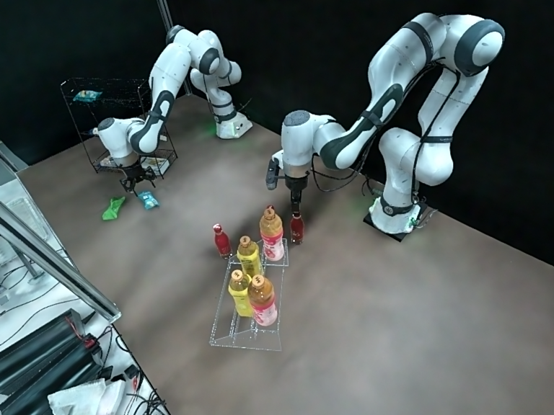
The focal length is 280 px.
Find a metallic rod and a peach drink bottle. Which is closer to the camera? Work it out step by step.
Metallic rod: at (32, 281), depth ≈ 107.9 cm
Peach drink bottle: at (258, 302), depth ≈ 66.3 cm
Depths: 66.3 < 107.9
Answer: peach drink bottle
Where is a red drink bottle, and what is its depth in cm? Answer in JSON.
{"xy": [223, 248], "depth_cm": 104.8}
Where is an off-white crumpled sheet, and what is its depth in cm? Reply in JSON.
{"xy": [82, 402], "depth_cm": 78.2}
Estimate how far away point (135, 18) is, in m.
1.659
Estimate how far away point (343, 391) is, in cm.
79.9
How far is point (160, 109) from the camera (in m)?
1.036
